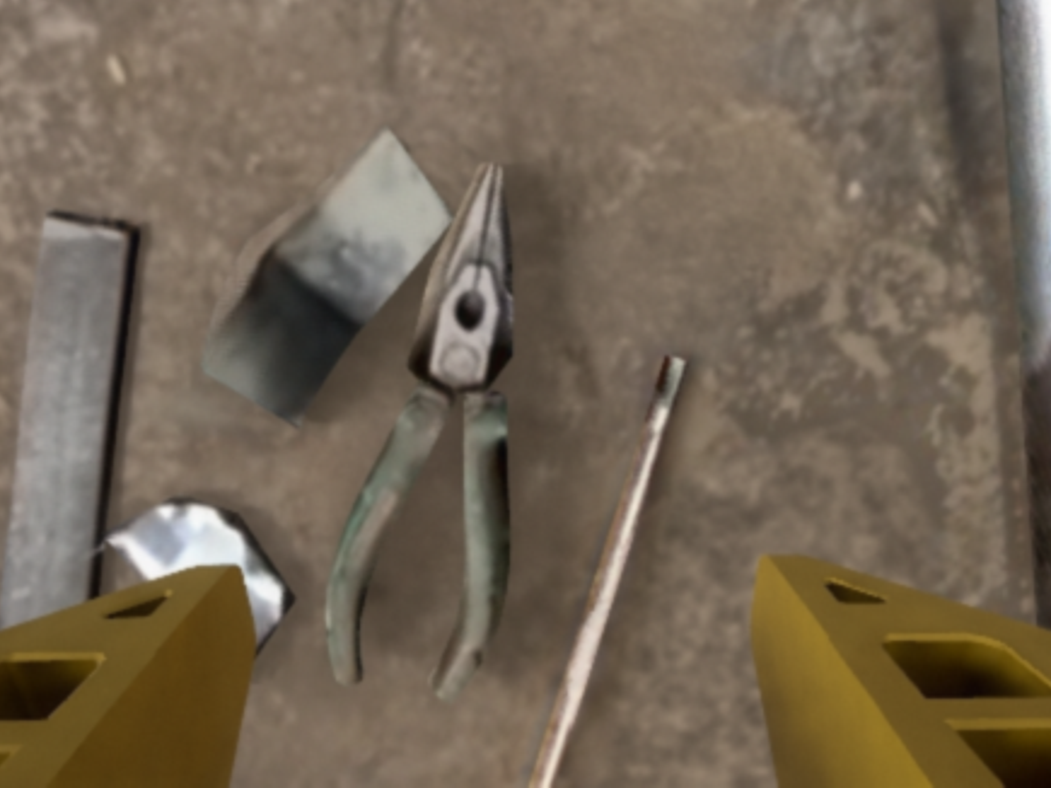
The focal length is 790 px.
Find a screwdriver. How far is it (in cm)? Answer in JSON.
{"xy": [648, 450], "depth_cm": 24.3}
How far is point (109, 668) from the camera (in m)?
0.067
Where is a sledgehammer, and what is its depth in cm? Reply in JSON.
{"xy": [1049, 80], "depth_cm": 20.7}
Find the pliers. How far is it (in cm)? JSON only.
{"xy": [474, 264], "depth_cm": 22.8}
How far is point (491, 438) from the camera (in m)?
0.231
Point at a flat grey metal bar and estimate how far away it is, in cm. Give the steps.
Position in the image: (73, 349)
Opposite edges: (19, 418), (117, 429)
Size in pixels = √((117 - 19)² + (429 - 418)²) = 99 px
Real size ≈ 2.9 cm
Distance = focal length · real size / size in pixels = 790 · 2.9 / 99 = 23.1 cm
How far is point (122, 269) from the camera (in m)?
0.239
